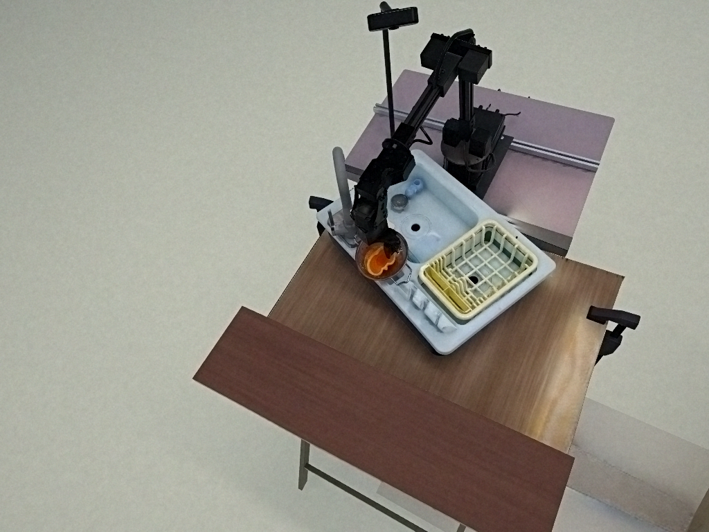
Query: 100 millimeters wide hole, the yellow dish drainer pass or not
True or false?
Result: false
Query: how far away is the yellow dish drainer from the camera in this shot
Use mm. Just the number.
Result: 899
